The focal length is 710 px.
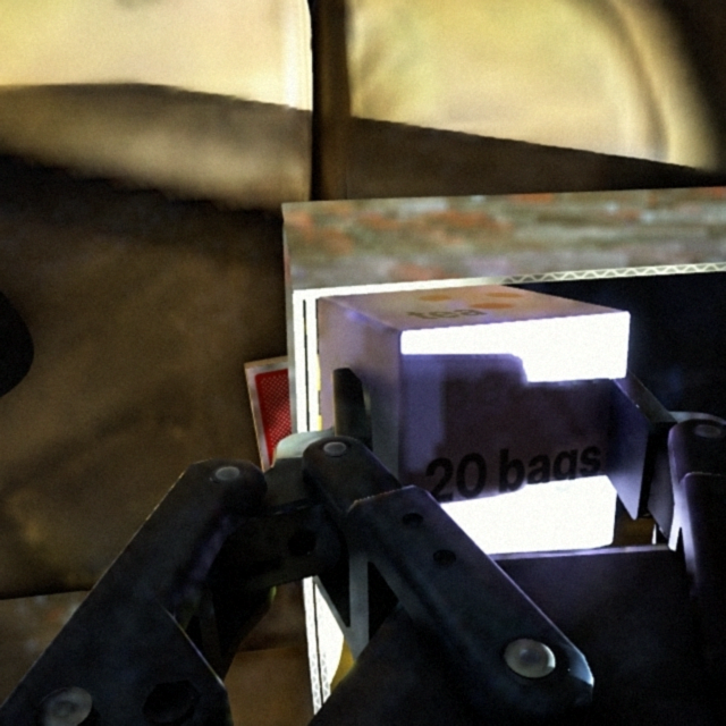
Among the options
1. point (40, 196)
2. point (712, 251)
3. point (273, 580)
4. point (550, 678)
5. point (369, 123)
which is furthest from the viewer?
point (369, 123)

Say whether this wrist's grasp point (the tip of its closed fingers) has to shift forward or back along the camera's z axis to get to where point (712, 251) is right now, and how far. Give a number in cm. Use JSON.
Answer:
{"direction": "forward", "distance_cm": 9.4}

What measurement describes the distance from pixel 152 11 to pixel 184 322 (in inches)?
7.83

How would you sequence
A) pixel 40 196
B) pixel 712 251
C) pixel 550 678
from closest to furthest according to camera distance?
pixel 550 678 → pixel 712 251 → pixel 40 196

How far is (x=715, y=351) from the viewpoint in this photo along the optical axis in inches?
20.06

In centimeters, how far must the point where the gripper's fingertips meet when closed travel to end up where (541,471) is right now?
3.0

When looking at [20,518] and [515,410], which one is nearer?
[515,410]

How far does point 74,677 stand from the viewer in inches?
3.07

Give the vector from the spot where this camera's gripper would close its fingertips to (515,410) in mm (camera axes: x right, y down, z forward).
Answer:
(6, 3, -28)

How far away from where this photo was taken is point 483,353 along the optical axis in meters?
0.140

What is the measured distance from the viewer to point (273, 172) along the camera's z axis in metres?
0.476

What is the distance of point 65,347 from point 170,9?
0.226 meters

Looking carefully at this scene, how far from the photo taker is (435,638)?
3.15 inches

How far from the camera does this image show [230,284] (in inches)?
19.34

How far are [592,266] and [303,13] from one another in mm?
329

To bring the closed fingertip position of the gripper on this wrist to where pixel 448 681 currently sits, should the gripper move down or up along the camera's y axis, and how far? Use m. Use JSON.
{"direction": "down", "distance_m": 0.029}

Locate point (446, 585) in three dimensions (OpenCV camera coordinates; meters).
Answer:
(0.010, 0.026, 0.083)

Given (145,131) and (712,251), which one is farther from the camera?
(145,131)

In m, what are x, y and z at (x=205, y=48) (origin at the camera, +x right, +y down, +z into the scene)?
(-0.102, -0.203, 0.456)

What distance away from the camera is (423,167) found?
0.490 m

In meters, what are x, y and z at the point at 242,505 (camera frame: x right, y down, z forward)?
(-0.019, 0.022, 0.110)

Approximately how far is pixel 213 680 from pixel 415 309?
0.098 m

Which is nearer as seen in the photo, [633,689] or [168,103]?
[633,689]

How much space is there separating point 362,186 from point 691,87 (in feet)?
0.827

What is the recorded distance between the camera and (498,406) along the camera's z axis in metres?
0.144

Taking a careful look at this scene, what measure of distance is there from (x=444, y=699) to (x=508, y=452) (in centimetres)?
7.5

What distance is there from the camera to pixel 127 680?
7.8 centimetres
